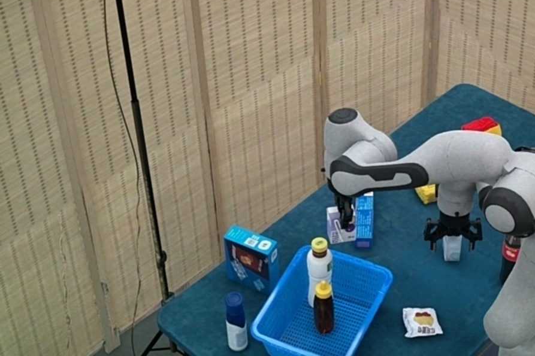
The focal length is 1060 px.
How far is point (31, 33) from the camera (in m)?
2.81
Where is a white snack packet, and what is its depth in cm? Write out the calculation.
Pixel: (417, 318)
Edges: (404, 323), (437, 319)
Size in the image = sqrt((437 - 404)**2 + (323 - 319)**2) = 33 px
Physical size ~ 8.6 cm
Depth = focal length * physical size / size in the image = 1060 * 8.6 / 33 = 276.2 cm
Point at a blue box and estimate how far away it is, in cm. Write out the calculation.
Pixel: (244, 268)
Edges: (224, 249), (279, 271)
Size in the image = sqrt((279 - 224)**2 + (271 - 249)**2) = 59 px
Physical size ~ 15.8 cm
Depth = focal length * physical size / size in the image = 1060 * 15.8 / 59 = 283.9 cm
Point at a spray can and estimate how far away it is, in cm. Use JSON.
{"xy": [239, 340], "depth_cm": 270.7}
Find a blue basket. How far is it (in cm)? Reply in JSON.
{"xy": [299, 260], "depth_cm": 284.1}
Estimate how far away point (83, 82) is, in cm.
302.5
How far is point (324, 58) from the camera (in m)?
3.68
